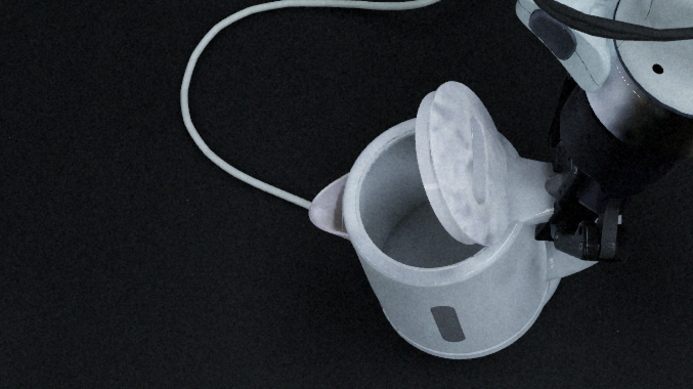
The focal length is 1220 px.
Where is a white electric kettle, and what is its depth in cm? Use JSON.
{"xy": [448, 212], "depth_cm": 71.9}
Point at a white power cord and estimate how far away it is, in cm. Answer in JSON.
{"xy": [184, 90], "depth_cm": 110.5}
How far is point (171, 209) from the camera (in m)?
1.07
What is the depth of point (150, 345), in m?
1.03
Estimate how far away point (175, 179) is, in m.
1.08
